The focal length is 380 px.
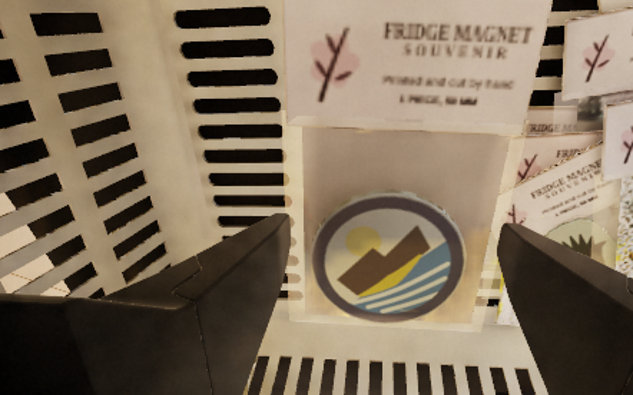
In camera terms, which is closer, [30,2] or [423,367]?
[30,2]

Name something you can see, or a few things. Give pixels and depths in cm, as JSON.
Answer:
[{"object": "round magnet packet", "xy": [424, 183], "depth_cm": 9.7}]

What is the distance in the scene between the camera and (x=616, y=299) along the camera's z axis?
2.37 inches

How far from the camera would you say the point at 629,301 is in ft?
0.196

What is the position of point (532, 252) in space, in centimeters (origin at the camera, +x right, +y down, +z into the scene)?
(5.1, 1.3, 8.4)

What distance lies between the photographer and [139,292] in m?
0.065

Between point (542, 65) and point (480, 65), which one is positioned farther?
point (542, 65)

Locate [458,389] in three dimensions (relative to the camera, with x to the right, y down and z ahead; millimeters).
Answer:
(75, 100, 192)

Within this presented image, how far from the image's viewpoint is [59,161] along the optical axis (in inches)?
5.72

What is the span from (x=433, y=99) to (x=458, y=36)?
15mm

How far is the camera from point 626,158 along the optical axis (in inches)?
5.86

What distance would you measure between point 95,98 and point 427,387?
11.53 inches

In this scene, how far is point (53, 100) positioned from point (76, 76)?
13mm

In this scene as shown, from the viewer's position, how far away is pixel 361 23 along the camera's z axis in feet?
0.284

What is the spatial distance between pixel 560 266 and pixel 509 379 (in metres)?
0.154

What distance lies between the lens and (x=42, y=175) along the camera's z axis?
0.461 feet

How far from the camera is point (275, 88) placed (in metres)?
0.180

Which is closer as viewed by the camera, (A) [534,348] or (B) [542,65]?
(A) [534,348]
